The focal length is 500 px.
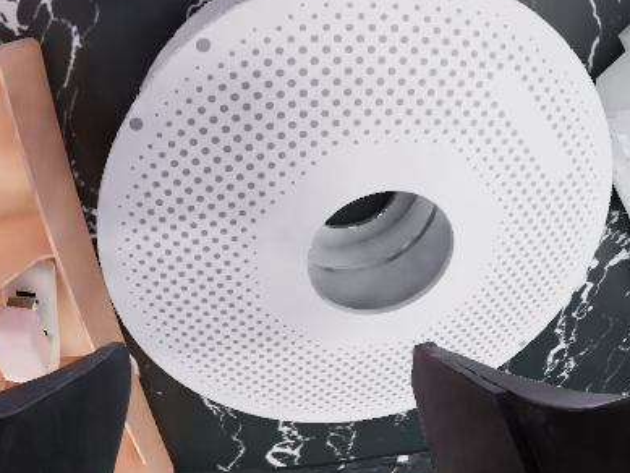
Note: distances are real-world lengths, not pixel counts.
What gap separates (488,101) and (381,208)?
4.09 inches

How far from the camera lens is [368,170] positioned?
0.522 ft

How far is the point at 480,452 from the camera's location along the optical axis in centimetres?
9.9

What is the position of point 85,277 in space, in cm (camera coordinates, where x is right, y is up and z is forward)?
(-10.6, -1.8, 21.4)

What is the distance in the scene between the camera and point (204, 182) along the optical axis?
0.498 feet

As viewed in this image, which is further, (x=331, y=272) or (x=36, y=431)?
(x=331, y=272)

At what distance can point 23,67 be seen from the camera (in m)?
0.158

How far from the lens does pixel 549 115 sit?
0.515ft

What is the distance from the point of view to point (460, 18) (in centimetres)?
13.5

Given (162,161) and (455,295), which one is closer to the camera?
(162,161)

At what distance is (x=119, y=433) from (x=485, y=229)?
0.142 m

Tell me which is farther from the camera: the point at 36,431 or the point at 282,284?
the point at 282,284

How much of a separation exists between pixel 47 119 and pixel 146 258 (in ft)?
0.258

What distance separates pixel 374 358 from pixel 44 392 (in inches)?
5.87

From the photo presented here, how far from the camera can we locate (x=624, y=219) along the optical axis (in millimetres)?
280

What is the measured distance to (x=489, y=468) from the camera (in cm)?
9.4

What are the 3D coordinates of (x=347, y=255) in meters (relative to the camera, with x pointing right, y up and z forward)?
(0.016, -0.009, 0.246)
